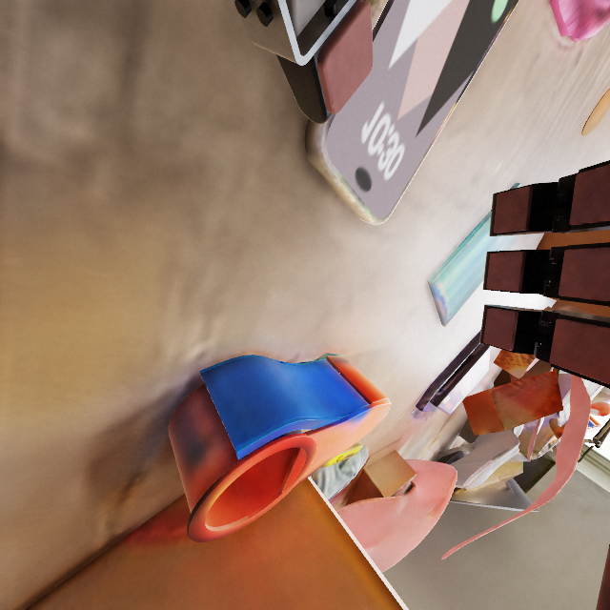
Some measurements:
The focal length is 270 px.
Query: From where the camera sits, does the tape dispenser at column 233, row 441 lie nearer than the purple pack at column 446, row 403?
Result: yes
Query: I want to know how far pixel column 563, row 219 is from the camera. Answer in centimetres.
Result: ~14.2 cm
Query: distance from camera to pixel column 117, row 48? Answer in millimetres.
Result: ~84 mm
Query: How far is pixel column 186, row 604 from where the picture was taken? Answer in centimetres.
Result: ~17.7 cm
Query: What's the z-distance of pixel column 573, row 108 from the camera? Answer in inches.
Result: ~10.9 in
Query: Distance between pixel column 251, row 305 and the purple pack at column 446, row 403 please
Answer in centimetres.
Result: ~54.5 cm
